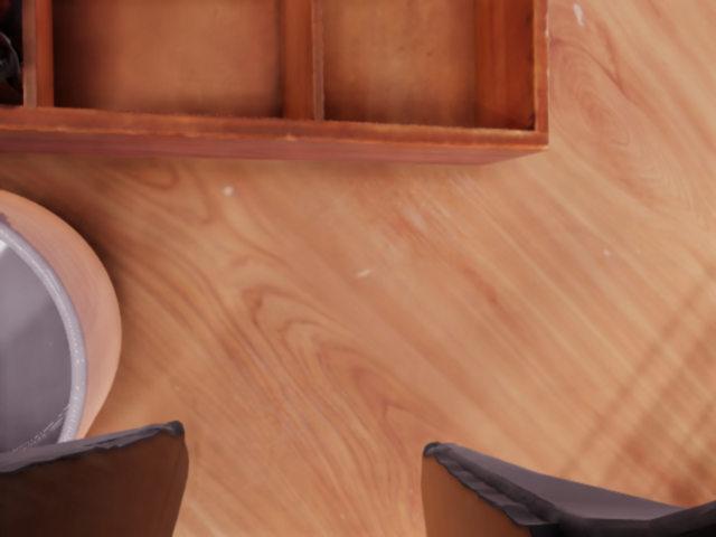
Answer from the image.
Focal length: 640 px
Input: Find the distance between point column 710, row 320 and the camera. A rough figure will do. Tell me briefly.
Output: Roughly 33 cm from the viewpoint.
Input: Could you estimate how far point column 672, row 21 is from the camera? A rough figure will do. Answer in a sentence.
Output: Point column 672, row 21 sits about 32 cm away.
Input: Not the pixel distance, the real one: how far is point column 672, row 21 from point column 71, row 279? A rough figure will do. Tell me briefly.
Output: About 30 cm apart.
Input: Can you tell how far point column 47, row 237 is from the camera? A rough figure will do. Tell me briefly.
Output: 17 cm, roughly.
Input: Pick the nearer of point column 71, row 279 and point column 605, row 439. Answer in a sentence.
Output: Point column 71, row 279 is in front.
